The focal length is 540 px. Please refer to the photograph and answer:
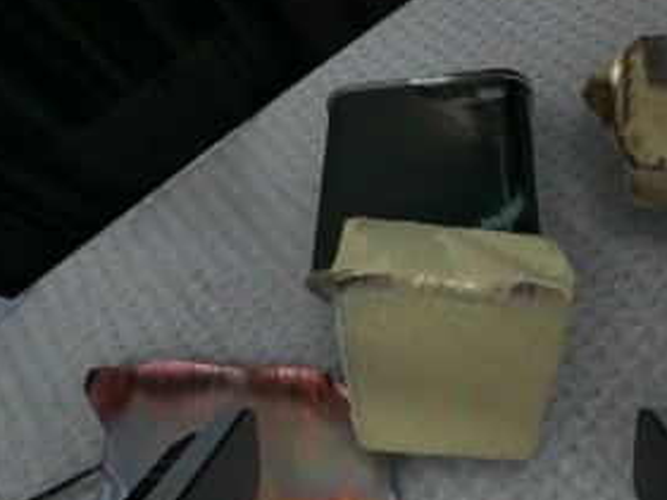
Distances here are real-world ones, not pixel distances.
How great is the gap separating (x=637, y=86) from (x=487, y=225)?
87mm

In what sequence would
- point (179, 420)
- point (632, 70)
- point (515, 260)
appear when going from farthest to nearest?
point (179, 420) → point (632, 70) → point (515, 260)

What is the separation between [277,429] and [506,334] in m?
0.112

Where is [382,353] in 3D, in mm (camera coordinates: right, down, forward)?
(17, 32, 170)

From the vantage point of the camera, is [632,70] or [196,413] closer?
[632,70]

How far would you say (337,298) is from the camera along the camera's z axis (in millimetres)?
159

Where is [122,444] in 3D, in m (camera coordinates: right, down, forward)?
(-0.082, 0.079, 0.246)

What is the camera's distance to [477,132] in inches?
7.78

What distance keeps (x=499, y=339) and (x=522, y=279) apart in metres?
0.023

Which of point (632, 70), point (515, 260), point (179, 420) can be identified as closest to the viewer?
point (515, 260)

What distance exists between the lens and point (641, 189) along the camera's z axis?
20.2 centimetres

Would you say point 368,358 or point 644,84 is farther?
point 644,84

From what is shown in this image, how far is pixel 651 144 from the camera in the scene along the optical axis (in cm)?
18.5

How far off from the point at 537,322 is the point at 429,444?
0.069m

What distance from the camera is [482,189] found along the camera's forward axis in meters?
0.189

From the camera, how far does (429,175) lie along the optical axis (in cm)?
19.8

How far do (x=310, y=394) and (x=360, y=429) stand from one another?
0.042 m

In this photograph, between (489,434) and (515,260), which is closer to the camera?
(515,260)

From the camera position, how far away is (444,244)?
0.529 ft

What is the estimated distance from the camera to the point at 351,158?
0.699 ft

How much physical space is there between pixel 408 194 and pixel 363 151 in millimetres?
27

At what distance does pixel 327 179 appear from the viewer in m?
0.216

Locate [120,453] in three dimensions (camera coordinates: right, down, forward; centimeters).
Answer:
(-8.2, 8.2, 24.5)
